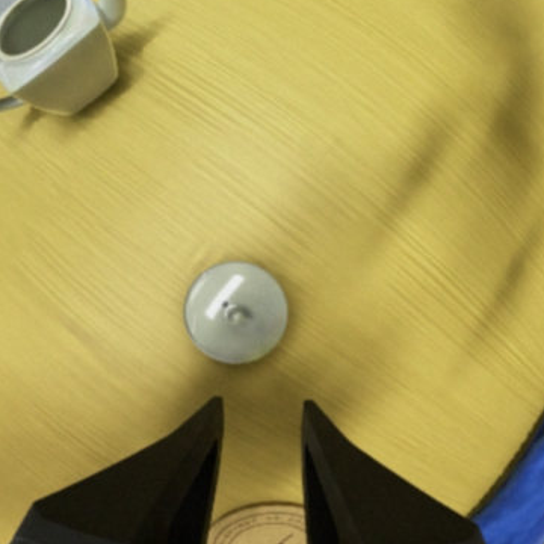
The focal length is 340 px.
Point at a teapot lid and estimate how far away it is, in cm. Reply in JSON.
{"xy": [224, 318], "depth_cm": 18.0}
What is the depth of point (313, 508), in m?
0.079
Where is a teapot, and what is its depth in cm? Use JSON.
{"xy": [27, 41], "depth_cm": 14.7}
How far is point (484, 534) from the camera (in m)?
0.183
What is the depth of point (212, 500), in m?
0.085
